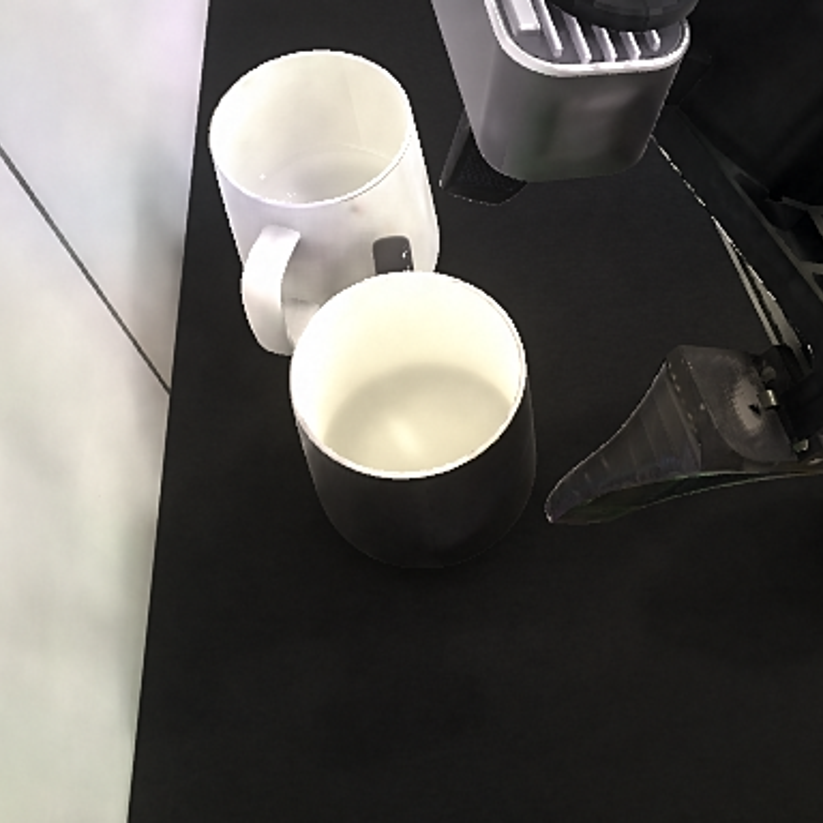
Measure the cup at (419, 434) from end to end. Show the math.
Physical size: about 13.1 cm
Edges: (380, 238), (445, 565)
Apparent size = sqrt((445 - 380)^2 + (565 - 238)^2) = 333 px
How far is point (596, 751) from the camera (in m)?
0.353
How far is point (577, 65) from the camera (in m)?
0.112
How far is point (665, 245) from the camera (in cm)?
45.3
